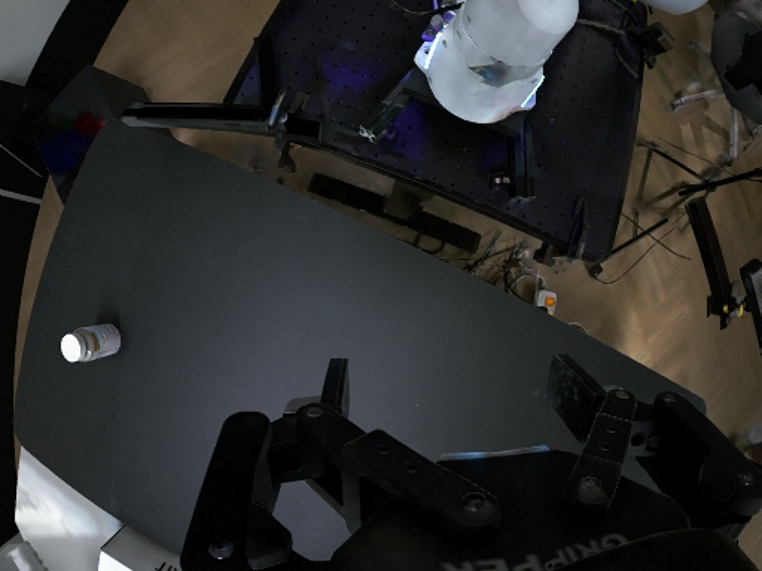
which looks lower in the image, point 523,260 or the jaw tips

The jaw tips.

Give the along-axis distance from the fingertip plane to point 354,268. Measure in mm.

393 millimeters.

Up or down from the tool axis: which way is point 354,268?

Down.

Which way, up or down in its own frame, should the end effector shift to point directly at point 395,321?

Down.

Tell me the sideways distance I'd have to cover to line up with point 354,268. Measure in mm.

Left: 57 millimeters.

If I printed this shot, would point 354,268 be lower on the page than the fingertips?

No.

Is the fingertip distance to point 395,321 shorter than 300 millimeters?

No.

